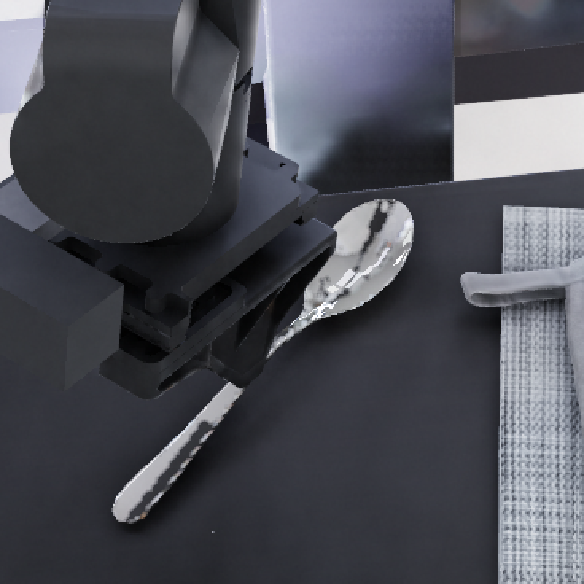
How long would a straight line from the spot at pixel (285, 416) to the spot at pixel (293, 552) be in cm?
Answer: 6.2 cm
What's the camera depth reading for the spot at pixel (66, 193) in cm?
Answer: 71.3 cm
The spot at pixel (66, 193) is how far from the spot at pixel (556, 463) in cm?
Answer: 29.1 cm
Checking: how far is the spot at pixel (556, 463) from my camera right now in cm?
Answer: 94.0 cm
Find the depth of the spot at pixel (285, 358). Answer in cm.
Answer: 97.8 cm
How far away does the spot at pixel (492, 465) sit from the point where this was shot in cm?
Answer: 94.4 cm
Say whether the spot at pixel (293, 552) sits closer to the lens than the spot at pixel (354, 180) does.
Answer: yes
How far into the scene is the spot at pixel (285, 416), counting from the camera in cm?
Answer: 96.0 cm
